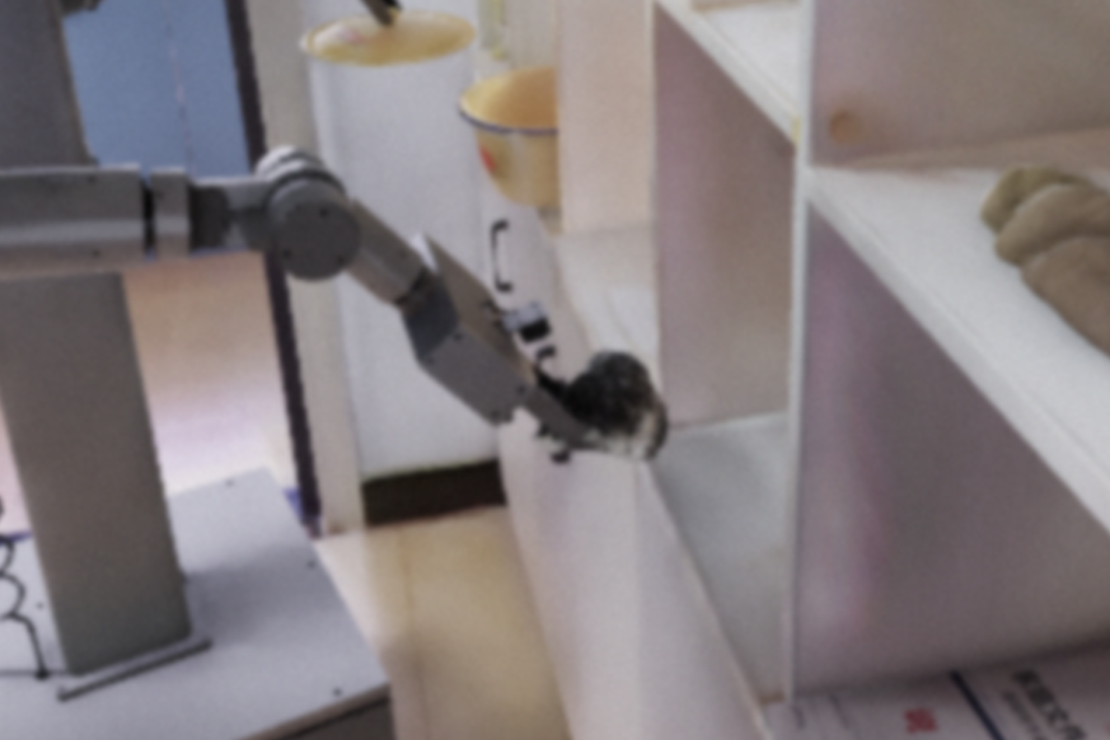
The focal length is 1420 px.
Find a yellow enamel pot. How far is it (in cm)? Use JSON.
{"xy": [528, 172], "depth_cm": 169.2}
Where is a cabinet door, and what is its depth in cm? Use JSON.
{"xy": [605, 650], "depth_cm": 163.4}
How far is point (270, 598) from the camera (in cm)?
182.8
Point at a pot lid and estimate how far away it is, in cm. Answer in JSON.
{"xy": [431, 40], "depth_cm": 181.2}
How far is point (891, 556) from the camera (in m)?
0.93
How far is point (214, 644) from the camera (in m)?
1.75
